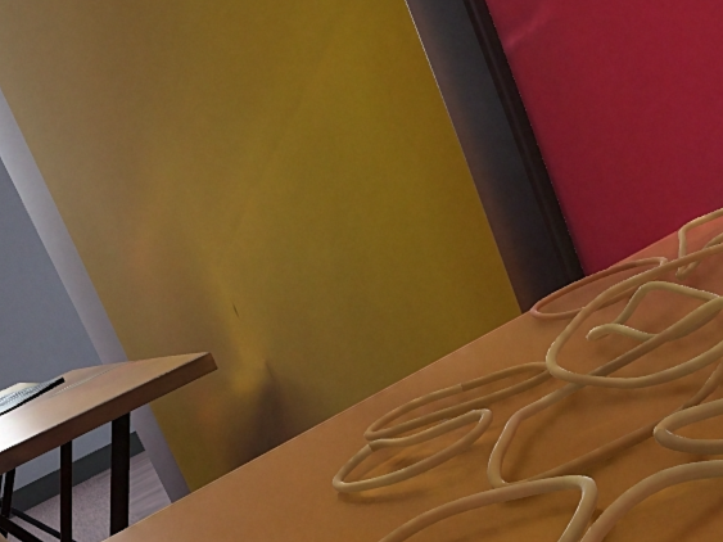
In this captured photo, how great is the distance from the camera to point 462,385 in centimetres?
19.2

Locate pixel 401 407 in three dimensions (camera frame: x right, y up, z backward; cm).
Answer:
(0.8, -2.8, -19.1)

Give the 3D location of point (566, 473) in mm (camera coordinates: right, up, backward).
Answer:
(27, -27, -121)

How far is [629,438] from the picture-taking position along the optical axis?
0.123 metres

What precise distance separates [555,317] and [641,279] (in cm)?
4.3

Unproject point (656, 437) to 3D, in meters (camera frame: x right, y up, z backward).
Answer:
(0.035, -0.020, -0.108)

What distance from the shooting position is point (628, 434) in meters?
0.123

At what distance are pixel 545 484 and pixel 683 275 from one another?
0.330 feet

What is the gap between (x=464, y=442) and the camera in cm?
14.5

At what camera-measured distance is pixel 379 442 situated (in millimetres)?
170

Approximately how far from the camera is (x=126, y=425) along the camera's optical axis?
0.940 m

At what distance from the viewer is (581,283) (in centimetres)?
25.2

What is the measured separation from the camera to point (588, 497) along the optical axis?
0.101 meters

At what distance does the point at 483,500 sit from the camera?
0.117m
